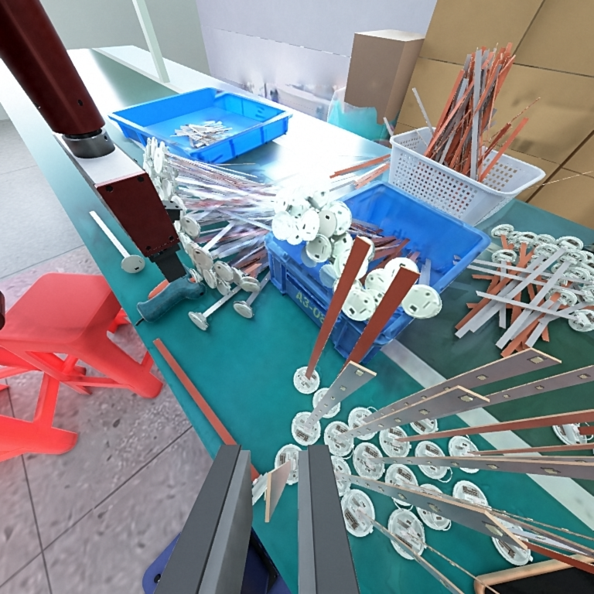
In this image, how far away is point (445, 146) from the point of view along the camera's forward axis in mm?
609

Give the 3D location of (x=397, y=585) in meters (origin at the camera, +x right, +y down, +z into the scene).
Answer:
(0.109, 0.314, 0.242)

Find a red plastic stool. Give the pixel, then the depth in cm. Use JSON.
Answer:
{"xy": [78, 314], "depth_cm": 70.8}

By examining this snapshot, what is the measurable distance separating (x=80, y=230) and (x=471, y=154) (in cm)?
98.4

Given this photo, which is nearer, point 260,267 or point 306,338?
point 306,338

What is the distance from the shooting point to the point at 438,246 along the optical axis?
0.476 metres

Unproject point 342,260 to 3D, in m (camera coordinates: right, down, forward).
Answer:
(0.061, -0.049, 0.299)

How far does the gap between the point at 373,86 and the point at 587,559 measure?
6.168 feet

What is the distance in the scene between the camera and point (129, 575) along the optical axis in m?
0.708

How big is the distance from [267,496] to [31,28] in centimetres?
31.3

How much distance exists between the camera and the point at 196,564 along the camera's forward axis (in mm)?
43

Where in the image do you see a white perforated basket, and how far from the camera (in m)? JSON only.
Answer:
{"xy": [445, 145], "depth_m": 0.607}

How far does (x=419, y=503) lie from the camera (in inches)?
4.00

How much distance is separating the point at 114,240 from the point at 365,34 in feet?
5.549

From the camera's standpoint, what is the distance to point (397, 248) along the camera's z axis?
0.482 m

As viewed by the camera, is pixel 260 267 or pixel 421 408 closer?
pixel 421 408

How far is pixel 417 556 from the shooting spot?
143 mm

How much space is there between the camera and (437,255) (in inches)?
19.21

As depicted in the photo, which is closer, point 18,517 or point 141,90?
point 18,517
